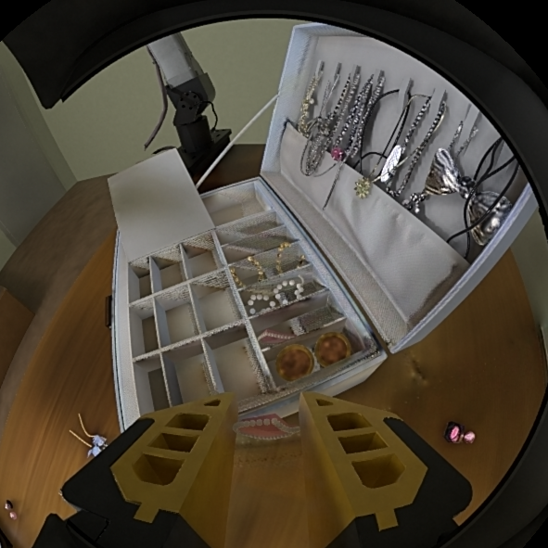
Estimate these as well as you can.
The separation between the fingertips and the beaded necklace at (337, 157) measures 7 inches.
To center on the silver pendant necklace at (439, 180), the arm must translate right.
In the camera picture, the vertical way to aim at the silver pendant necklace at (439, 180) is up.
The silver pendant necklace at (439, 180) sits 4 inches from the camera.
